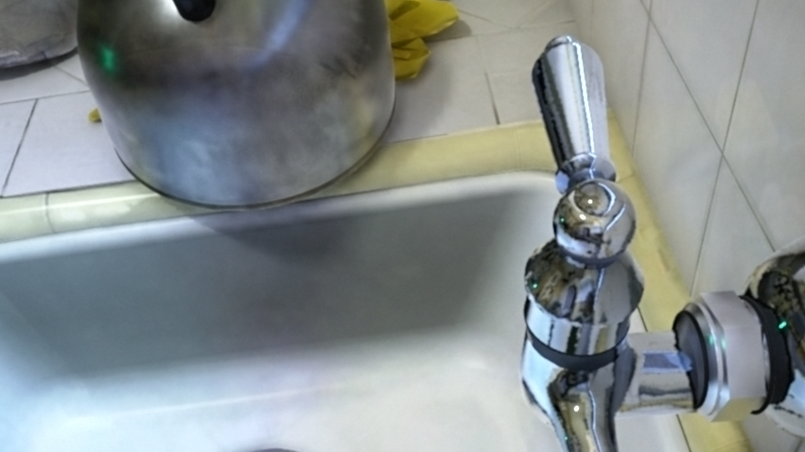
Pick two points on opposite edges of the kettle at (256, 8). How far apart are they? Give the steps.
Actual span: about 17.2 cm
Opposite edges: (76, 8), (386, 8)
Apparent span = 386 - 76 = 310 px
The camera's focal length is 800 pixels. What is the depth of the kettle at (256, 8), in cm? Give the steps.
Depth = focal length * actual span / apparent span = 800 * 17.2 / 310 = 44.4 cm
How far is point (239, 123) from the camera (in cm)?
43.3
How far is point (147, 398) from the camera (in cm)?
61.5
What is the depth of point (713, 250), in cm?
36.0
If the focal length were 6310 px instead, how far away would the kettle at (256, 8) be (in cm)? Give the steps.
Depth = focal length * actual span / apparent span = 6310 * 17.2 / 310 = 350.1 cm
